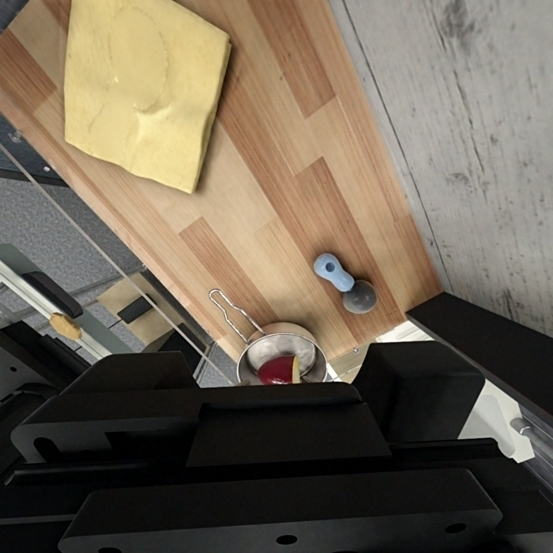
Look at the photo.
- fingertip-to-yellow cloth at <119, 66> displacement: 0.111 m left / 0.222 m up / 0.076 m forward
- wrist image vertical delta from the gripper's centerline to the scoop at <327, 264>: 0.072 m up
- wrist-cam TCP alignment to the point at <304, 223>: 0.031 m right / 0.112 m up
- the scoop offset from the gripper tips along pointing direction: 0.074 m
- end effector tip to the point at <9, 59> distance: 0.315 m
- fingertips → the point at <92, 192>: 0.231 m
